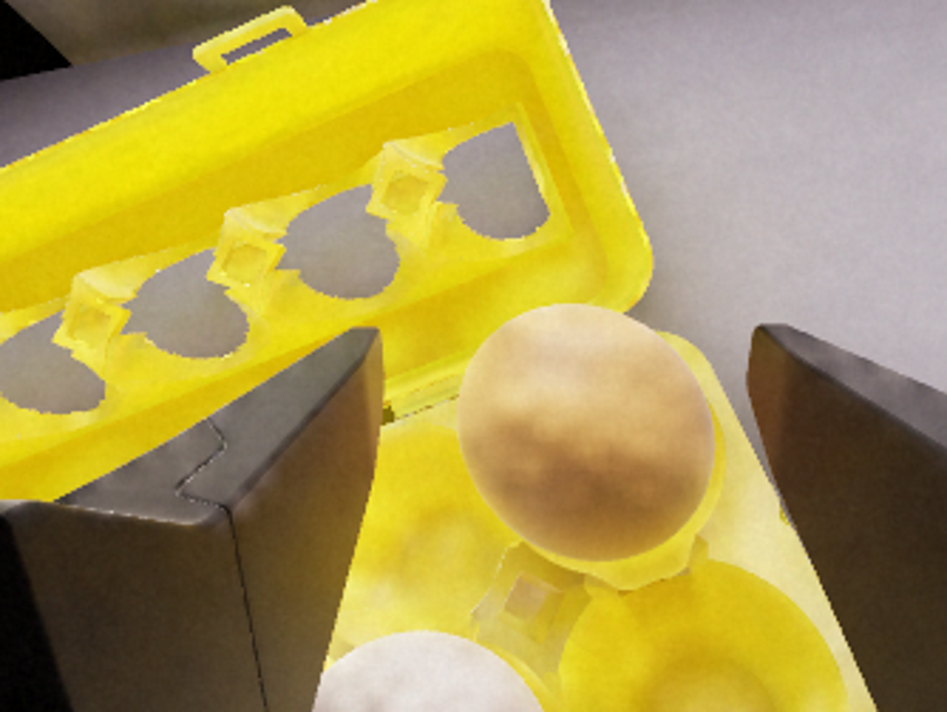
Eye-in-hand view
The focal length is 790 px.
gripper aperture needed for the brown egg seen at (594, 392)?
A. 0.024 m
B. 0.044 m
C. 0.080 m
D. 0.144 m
B.
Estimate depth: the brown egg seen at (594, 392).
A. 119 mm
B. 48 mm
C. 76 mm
A.
